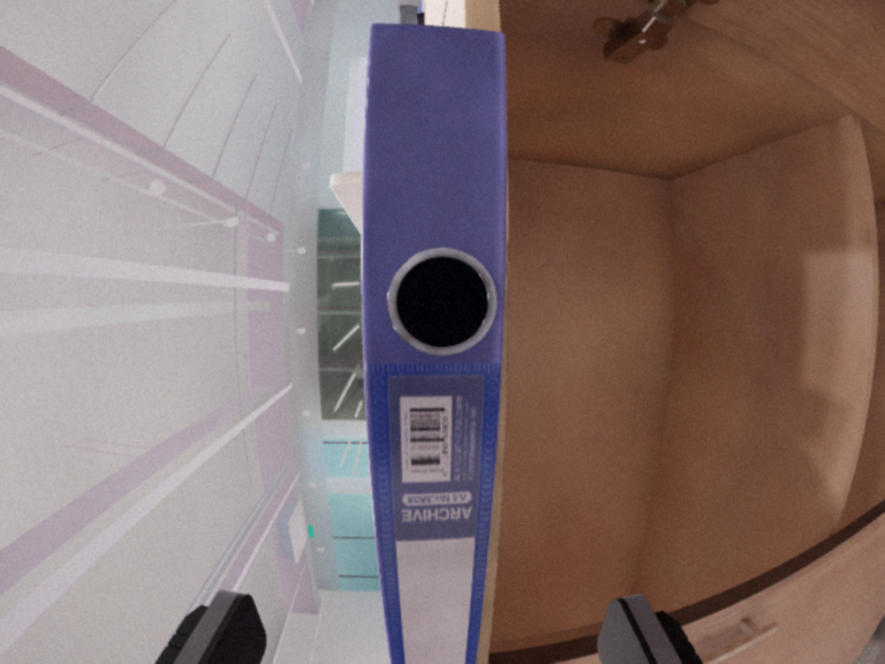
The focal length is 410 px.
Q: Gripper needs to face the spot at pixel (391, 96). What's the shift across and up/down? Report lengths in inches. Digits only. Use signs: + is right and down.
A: -0.4, -5.0
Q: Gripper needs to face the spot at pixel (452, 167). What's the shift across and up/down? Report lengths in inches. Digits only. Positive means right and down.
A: +0.2, -4.2
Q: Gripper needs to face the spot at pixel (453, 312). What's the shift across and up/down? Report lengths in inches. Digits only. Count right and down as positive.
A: +0.2, -2.7
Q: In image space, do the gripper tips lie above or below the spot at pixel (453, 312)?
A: below
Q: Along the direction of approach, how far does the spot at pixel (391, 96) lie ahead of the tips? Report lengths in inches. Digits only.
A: 1.4
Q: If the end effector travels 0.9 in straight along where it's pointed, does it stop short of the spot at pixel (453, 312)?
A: yes
